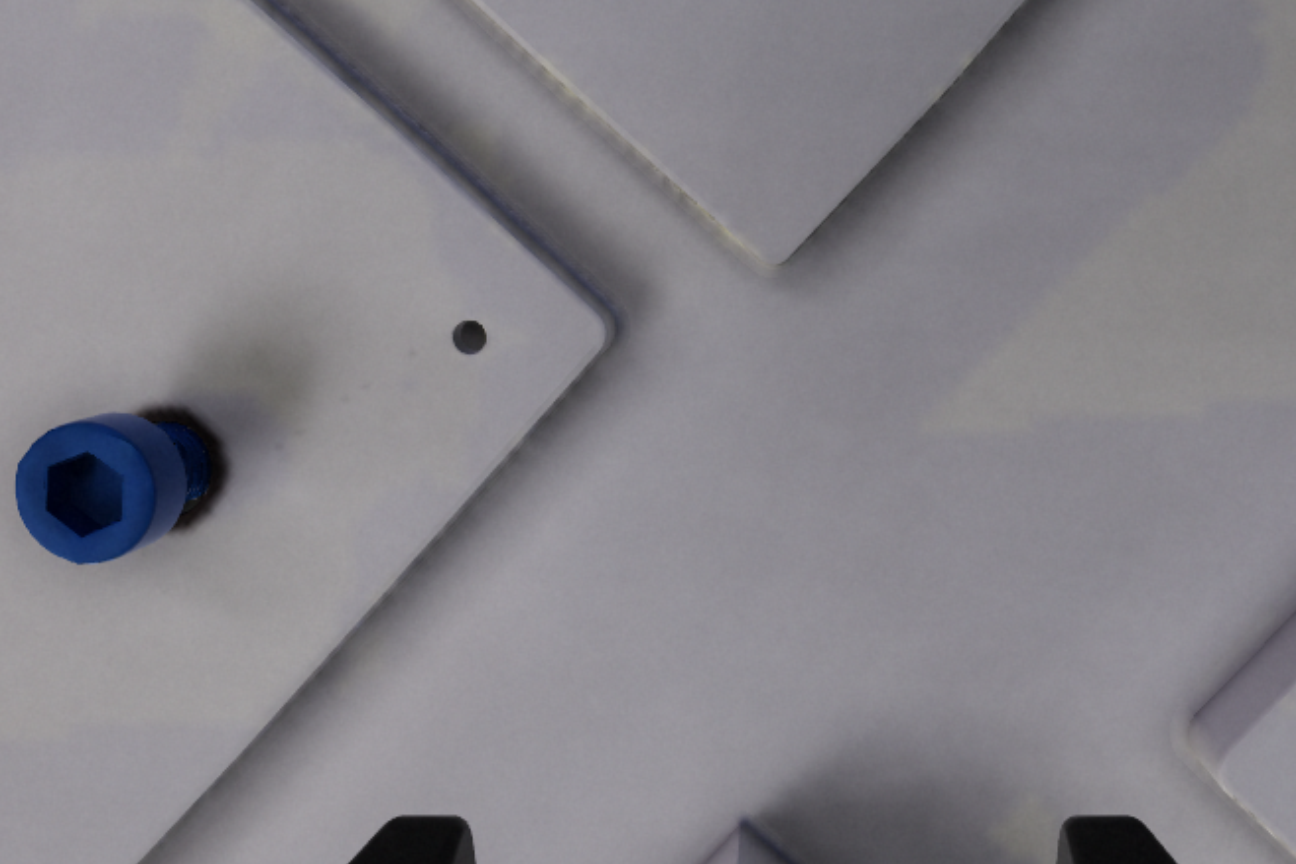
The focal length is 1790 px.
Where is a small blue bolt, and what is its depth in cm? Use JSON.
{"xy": [87, 518], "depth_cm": 16.1}
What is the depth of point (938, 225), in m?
0.183
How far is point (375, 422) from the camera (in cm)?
17.6
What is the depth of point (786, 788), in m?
0.188
